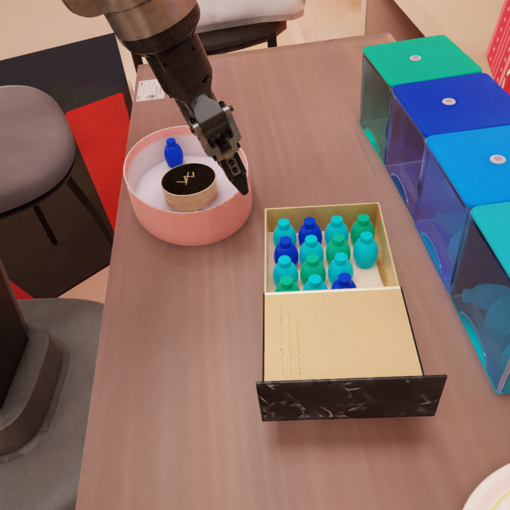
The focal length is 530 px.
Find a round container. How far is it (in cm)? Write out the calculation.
Position in the image: (177, 191)
Edges: (162, 191), (217, 182)
Apparent span = sqrt((217 - 162)^2 + (191 - 182)^2) = 56 px
Physical span: about 7.1 cm
Depth = focal length * physical span / apparent span = 530 * 7.1 / 56 = 67.2 cm
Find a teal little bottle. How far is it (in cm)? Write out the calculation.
Position in the image: (363, 257)
Edges: (353, 250), (378, 250)
Apparent span = 378 - 353 = 25 px
Physical span: about 2.6 cm
Depth = focal length * physical span / apparent span = 530 * 2.6 / 25 = 55.1 cm
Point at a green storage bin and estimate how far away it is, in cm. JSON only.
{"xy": [428, 55], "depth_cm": 69.7}
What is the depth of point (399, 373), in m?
0.425
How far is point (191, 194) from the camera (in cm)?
67.4
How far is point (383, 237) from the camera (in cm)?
56.4
